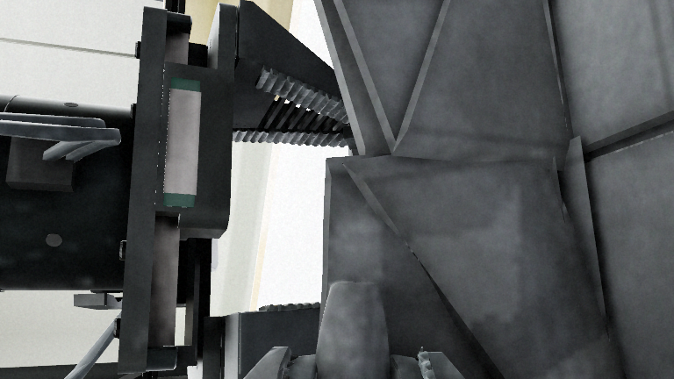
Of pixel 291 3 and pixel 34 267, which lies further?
pixel 291 3

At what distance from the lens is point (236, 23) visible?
0.530ft

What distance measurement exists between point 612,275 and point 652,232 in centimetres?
1.5

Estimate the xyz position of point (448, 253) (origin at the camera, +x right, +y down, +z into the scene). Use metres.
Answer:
(0.026, 0.015, 0.122)

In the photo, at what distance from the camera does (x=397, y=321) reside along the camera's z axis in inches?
4.34

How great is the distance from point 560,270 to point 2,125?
0.13 metres

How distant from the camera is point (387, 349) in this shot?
94 millimetres

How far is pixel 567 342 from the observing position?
0.401ft

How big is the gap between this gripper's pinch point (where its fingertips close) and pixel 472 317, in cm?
3.5

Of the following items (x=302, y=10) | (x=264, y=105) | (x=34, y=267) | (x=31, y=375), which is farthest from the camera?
(x=31, y=375)

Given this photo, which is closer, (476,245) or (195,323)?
(476,245)

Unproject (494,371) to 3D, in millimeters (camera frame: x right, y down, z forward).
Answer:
(34, 40, 116)

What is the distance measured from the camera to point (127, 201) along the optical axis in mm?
142

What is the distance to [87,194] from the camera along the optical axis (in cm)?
13.9

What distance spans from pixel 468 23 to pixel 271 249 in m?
0.41

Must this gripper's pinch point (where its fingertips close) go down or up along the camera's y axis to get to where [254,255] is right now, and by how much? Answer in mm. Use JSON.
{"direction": "down", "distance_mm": 189}

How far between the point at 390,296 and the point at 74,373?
0.19 m

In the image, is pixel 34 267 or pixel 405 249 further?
pixel 34 267

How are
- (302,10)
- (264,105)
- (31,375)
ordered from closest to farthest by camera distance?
(264,105)
(302,10)
(31,375)

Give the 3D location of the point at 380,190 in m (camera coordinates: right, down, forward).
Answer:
(0.010, 0.000, 0.122)

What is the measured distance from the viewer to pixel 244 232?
175.7cm

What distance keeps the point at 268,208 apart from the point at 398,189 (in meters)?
0.51

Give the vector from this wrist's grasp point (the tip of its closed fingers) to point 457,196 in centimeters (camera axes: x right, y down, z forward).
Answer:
(2.6, -3.3, 3.1)

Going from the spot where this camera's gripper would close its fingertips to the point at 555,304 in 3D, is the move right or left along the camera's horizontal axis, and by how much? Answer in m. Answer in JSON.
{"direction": "right", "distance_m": 0.048}

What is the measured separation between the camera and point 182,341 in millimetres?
1863

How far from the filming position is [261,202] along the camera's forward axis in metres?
1.73

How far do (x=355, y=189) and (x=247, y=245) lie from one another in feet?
5.55
